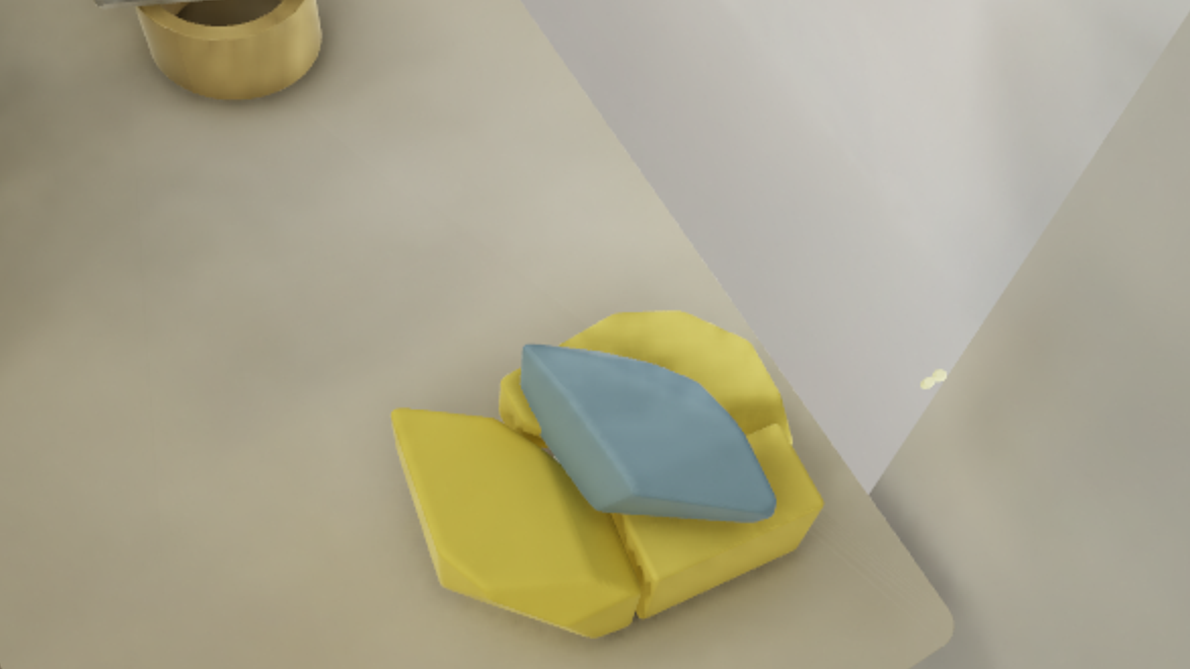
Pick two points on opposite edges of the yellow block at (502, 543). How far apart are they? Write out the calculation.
Physical span ≈ 7.5 cm
Endpoints: (483, 601), (536, 444)
Apparent span = √((536 - 483)² + (601 - 444)²) = 166 px
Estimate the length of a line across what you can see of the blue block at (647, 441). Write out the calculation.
Physical span ≈ 6.7 cm
Endpoints: (640, 514), (655, 365)
Apparent span = √((655 - 640)² + (514 - 365)²) = 150 px
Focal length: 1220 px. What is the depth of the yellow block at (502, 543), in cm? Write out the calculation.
Depth = focal length × physical span / apparent span = 1220 × 7.5 / 166 = 55.1 cm
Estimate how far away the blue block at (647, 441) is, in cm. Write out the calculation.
Depth = focal length × physical span / apparent span = 1220 × 6.7 / 150 = 54.5 cm
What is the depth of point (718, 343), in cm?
59.6
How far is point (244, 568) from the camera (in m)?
0.581
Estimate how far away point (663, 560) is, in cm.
55.3
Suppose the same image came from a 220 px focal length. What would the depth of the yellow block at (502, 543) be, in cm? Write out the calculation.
Depth = focal length × physical span / apparent span = 220 × 7.5 / 166 = 9.9 cm
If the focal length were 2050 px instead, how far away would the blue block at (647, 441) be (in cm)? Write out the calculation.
Depth = focal length × physical span / apparent span = 2050 × 6.7 / 150 = 91.6 cm
